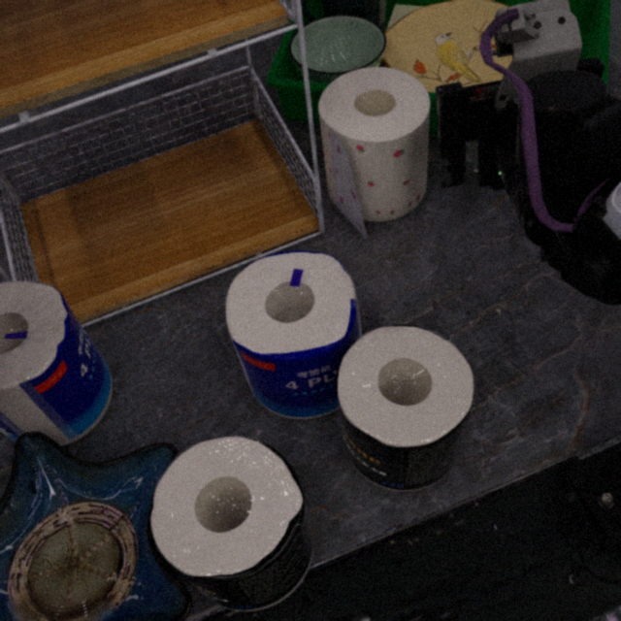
**Question:** Nearer to camera: the dark wrapped paper roll seen at [232, 540], or the blue wrapped paper roll seen at [299, 297]?
**Answer:** dark wrapped paper roll

**Question:** Along the camera's optical axis, how much farther is the point at [245, 421] than the white wire shelf seen at [24, 118], in centimeters? Leave out the unit.
**Answer:** 11.7

**Question:** how far between the point at [420, 260] and the white paper towel roll seen at [385, 186]
Give it in centimeters. Leave out the unit.
**Answer:** 8.3

